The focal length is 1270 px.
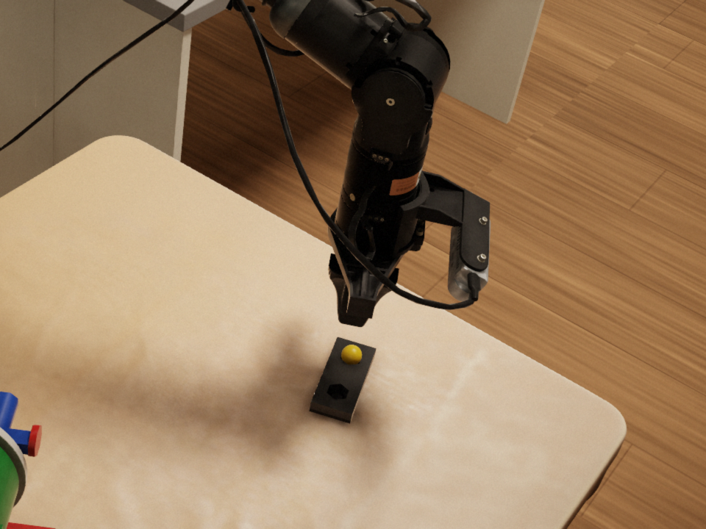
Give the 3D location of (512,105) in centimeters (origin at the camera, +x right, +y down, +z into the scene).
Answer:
(34.9, -34.9, 277.8)

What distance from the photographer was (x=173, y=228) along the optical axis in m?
1.21

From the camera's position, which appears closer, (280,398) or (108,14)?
(280,398)

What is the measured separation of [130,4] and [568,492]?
2.806 feet

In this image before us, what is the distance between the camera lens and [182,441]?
1.02 meters

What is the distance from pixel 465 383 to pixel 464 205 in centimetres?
20.2

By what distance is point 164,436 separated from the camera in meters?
1.02

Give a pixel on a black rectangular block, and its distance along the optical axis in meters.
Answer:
(342, 398), 1.073 meters

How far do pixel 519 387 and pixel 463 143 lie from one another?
5.392ft

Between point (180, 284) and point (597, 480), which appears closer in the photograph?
point (597, 480)

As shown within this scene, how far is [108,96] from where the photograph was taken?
167.9 centimetres

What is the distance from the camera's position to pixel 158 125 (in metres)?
1.65

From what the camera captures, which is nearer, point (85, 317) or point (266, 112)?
point (85, 317)

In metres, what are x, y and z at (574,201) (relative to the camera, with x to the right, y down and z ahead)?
(0.460, -0.130, 2.630)

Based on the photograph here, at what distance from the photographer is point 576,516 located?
1996 mm

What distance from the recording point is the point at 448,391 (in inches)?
43.64

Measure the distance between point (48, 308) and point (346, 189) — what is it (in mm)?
312

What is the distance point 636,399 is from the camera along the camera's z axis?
221.6cm
